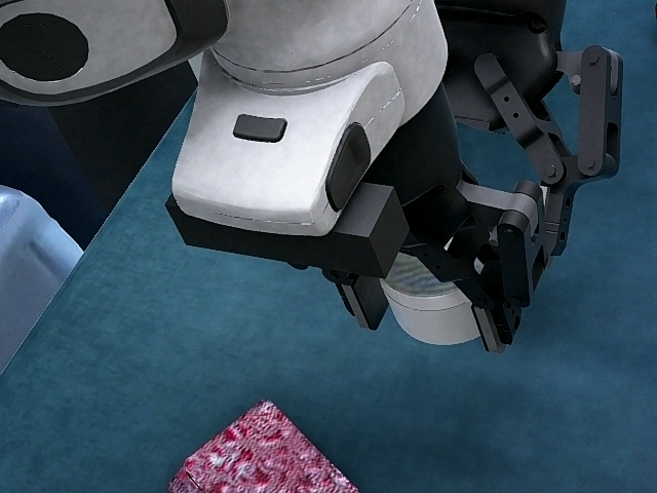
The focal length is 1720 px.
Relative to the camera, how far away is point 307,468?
0.887m

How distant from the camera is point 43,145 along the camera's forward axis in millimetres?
1227

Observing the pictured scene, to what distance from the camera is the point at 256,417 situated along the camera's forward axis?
3.012ft

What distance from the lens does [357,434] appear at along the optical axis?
91.4 centimetres

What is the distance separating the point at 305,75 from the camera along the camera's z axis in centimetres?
63.3

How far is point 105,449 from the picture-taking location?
956 millimetres

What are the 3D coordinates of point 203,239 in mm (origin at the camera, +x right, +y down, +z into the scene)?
(-50, -3, 683)

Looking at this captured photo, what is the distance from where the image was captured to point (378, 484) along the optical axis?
0.890 meters

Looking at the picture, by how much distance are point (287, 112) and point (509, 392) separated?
0.314 meters

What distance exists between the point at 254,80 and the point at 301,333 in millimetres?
344

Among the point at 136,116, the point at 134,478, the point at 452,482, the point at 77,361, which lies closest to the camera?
the point at 452,482

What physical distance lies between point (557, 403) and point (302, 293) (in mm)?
175

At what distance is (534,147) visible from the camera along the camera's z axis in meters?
0.795

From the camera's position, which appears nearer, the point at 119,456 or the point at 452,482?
the point at 452,482

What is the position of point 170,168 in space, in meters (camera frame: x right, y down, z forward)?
(-0.100, -0.049, 1.087)

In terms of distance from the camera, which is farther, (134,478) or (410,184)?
(134,478)

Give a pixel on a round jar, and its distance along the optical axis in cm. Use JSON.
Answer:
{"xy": [437, 323], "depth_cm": 79.5}

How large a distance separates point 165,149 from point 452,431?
307 millimetres
